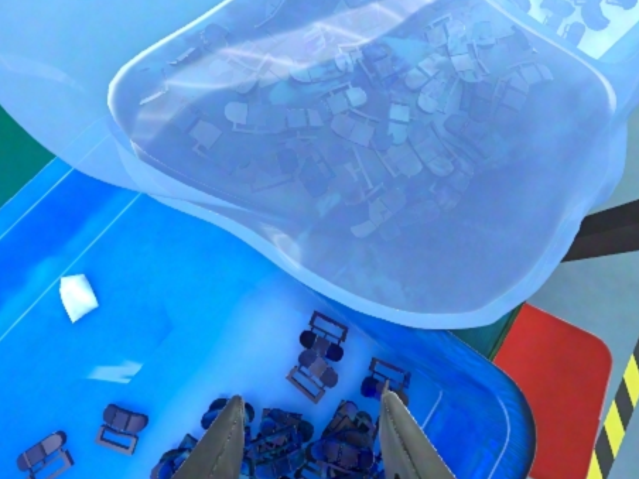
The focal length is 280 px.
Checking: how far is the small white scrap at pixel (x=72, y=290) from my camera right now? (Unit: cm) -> Close to 19.8 cm.
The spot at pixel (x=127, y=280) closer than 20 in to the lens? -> Yes.
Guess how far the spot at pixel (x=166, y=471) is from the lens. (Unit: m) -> I'd estimate 0.163 m.
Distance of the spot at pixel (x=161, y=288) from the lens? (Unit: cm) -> I'd estimate 20.4 cm.
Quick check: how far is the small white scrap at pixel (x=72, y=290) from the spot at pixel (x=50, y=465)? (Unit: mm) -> Best guess: 107 mm.
